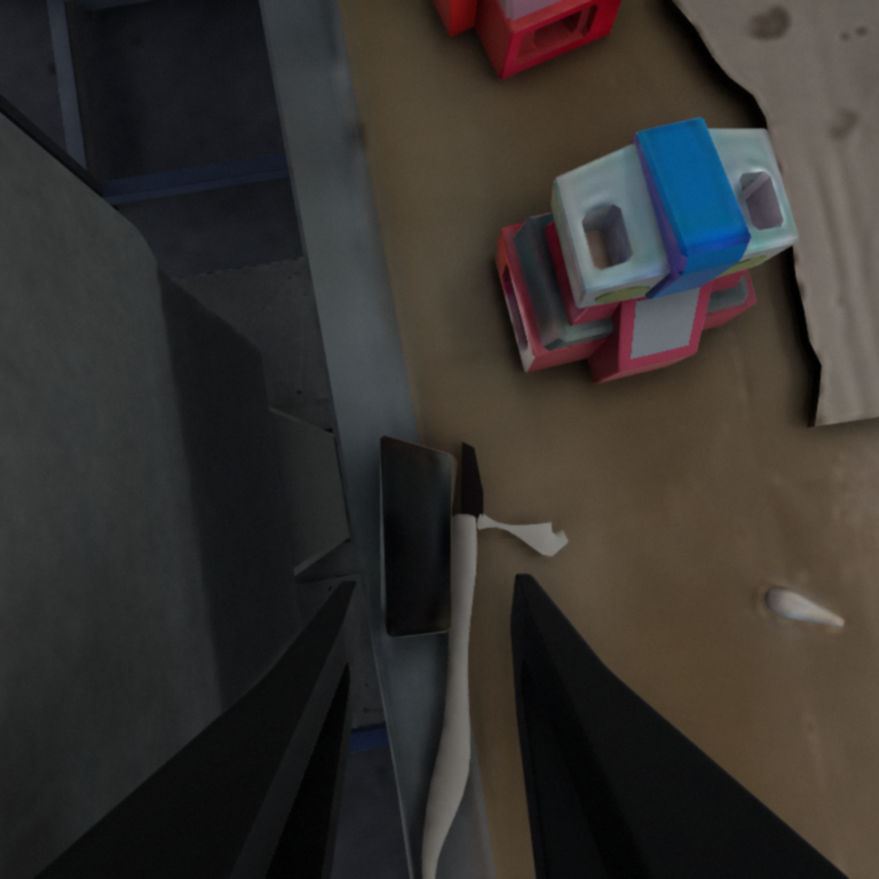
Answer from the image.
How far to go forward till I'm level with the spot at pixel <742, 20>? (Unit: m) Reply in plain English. The axial distance from the jaws to the spot at pixel <742, 20> is 0.087 m.
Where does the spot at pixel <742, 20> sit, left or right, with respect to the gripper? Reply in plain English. Compared with the jaws, the spot at pixel <742, 20> is off to the right.
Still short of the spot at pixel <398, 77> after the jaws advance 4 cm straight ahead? yes
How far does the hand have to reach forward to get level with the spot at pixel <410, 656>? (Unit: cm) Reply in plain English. In the gripper's forward direction, the gap from the tips to the spot at pixel <410, 656> measures 0.5 cm.
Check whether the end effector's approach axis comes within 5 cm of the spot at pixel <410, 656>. yes
